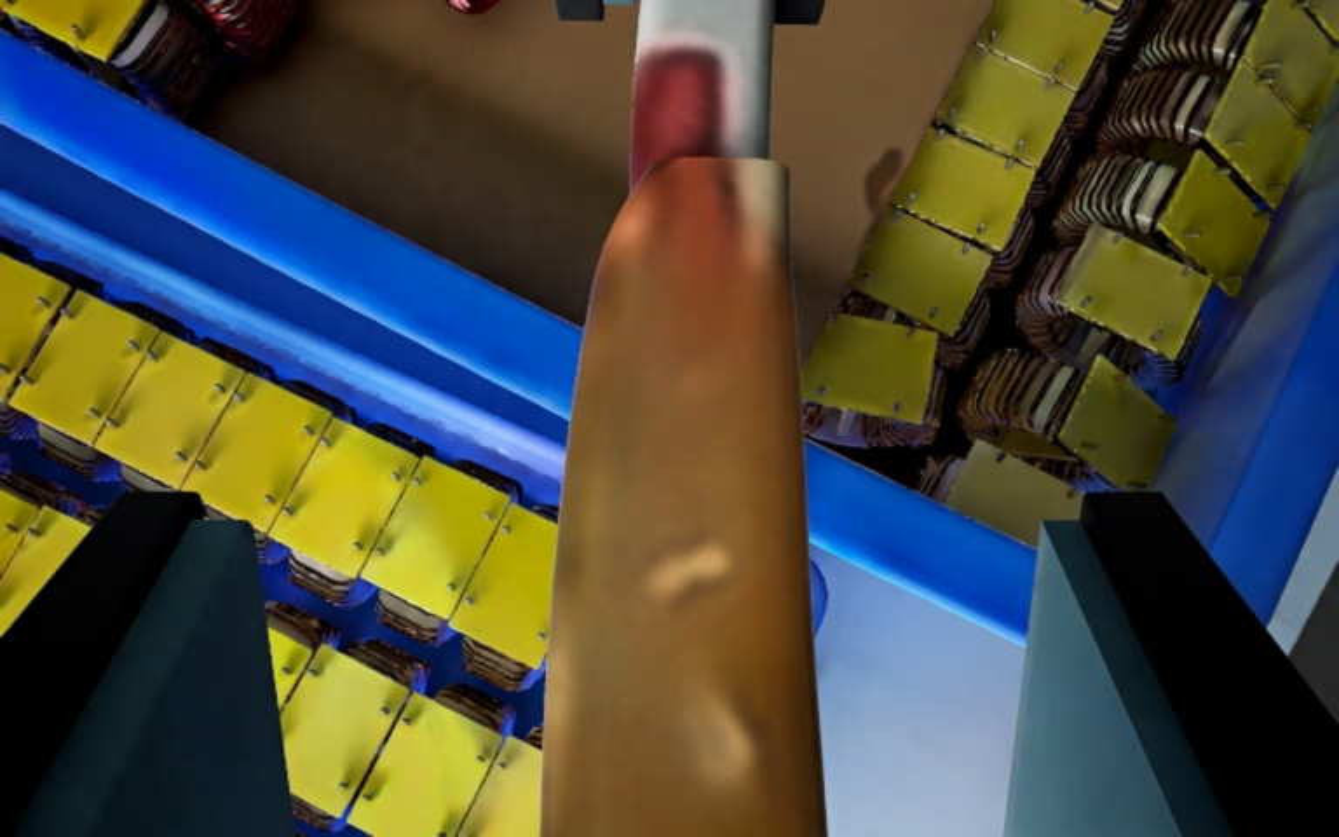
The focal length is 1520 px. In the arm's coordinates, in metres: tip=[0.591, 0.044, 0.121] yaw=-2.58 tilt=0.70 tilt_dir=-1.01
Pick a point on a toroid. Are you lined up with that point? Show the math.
Toroid: pixel (149, 459)
Where the gripper would land if lowered vertically: (650, 752)
Gap right in the picture ≈ -0.093 m
Gap up in the picture ≈ 0.056 m
Picture right, in the arm's axes = (cos(yaw), sin(yaw)) = (cos(-2.58), sin(-2.58)) = (-0.846, -0.533)
Picture up, in the arm's axes = (-sin(yaw), cos(yaw)) = (0.533, -0.846)
Move = gap right × picture right + gap up × picture up = -0.093 × (-0.846, -0.533) + 0.056 × (0.533, -0.846) = (0.109, 0.002) m
New position = tip + move = (0.591, 0.044) + (0.109, 0.002) = (0.700, 0.046) m
Distance to move = √(0.109² + 0.002²) = 0.109 m
Lined up (within 0.02 m)? 0.109 ≥ 0.02, so no
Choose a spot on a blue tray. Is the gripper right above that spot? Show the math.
Blue tray: pixel (478, 319)
Where the gripper would land if lowered vertically: (650, 752)
Gap right in the picture ≈ -0.029 m
Gap up in the picture ≈ 0.070 m
Picture right, in the arm's axes = (cos(yaw), sin(yaw)) = (cos(-2.58), sin(-2.58)) = (-0.846, -0.533)
Picture up, in the arm's axes = (-sin(yaw), cos(yaw)) = (0.533, -0.846)
Move = gap right × picture right + gap up × picture up = -0.029 × (-0.846, -0.533) + 0.070 × (0.533, -0.846) = (0.062, -0.044) m
New position = tip + move = (0.591, 0.044) + (0.062, -0.044) = (0.653, 0.000) m
Distance to move = √(0.062² + (-0.044)²) = 0.076 m
Lined up (within 0.02 m)? 0.076 ≥ 0.02, so no
